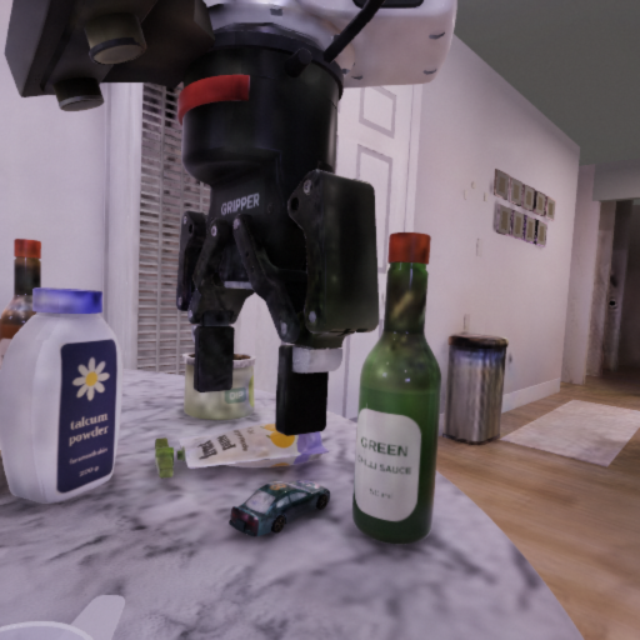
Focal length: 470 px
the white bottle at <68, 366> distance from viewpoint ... 29 centimetres
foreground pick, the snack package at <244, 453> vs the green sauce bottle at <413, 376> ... the green sauce bottle
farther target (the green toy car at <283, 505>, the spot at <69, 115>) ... the spot at <69, 115>
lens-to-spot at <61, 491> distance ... 29 centimetres
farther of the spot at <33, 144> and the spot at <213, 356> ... the spot at <33, 144>
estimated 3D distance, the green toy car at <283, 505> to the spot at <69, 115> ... 143 centimetres
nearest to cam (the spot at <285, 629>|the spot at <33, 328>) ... the spot at <285, 629>
